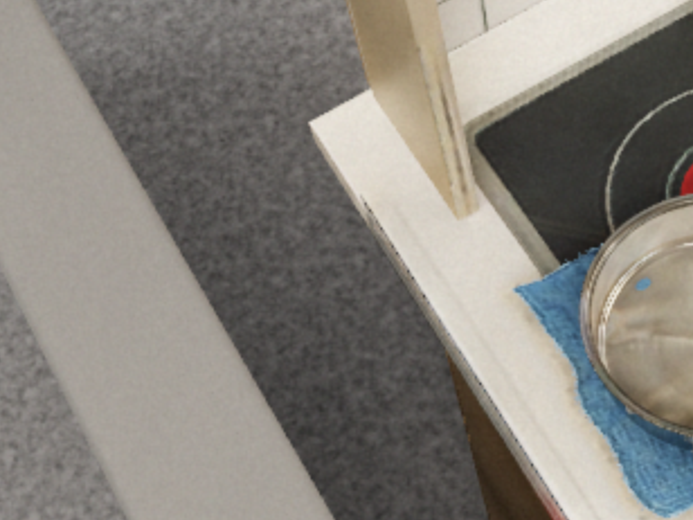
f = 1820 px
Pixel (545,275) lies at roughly 28.2 in from the camera.
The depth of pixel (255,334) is 57.1 in.
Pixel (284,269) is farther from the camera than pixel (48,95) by 38.1 in.
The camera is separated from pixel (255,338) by 57.1 in.
